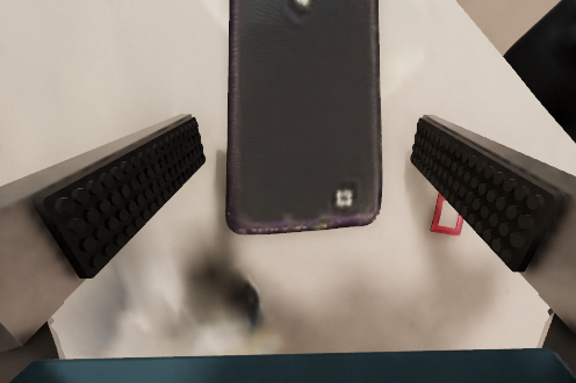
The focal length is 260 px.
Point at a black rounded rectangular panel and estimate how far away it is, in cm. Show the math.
Location: (326, 181)
Opposite edges: (227, 117), (380, 117)
Apparent size = 380 - 227 = 153 px
True size ≈ 8.3 cm
Distance = focal length · true size / apparent size = 260 · 8.3 / 153 = 14.1 cm
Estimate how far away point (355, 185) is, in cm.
14.0
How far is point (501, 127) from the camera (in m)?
0.145
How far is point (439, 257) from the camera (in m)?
0.141
